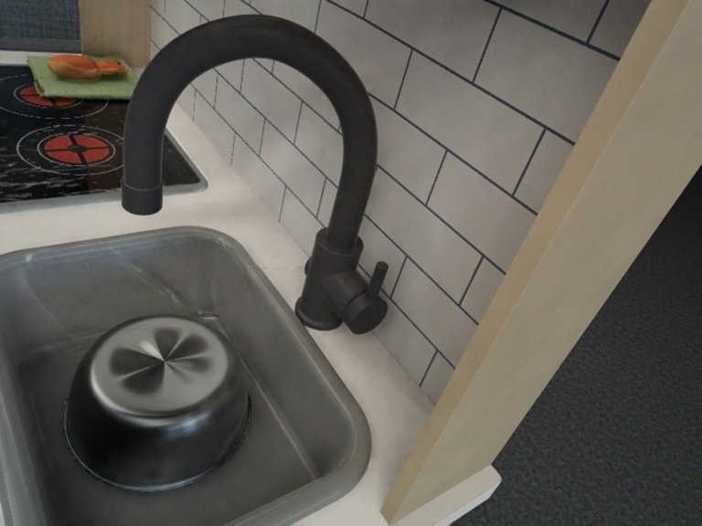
1. i need the depth for the orange toy at pixel column 56, row 63
[A] 545 mm
[B] 916 mm
[C] 2593 mm
[D] 1541 mm
A
2. i need the depth for the tap lever at pixel column 365, row 315
[A] 330 mm
[B] 176 mm
A
3. i need the depth for the silver metal bowl at pixel column 150, row 410
[A] 434 mm
[B] 305 mm
[C] 616 mm
B
4. i need the depth for the point at column 345, row 138
[A] 171 mm
[B] 298 mm
[C] 904 mm
[D] 519 mm
B
5. i need the depth for the point at column 382, row 253
[A] 2548 mm
[B] 1323 mm
[C] 357 mm
[D] 687 mm
C
